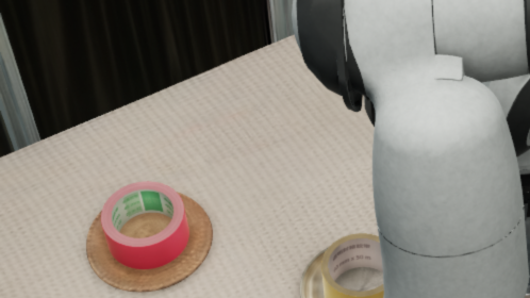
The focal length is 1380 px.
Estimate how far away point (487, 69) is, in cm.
98.5
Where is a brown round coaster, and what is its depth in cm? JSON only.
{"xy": [201, 224], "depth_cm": 170.6}
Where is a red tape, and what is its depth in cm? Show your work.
Location: (142, 253)
Edges: (134, 183), (155, 267)
Size in pixels = sqrt((155 - 134)**2 + (267 - 183)**2) = 87 px
Real size ~ 11.0 cm
Depth = focal length * real size / size in pixels = 1380 * 11.0 / 87 = 174.5 cm
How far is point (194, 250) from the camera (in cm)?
168.2
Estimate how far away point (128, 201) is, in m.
1.692
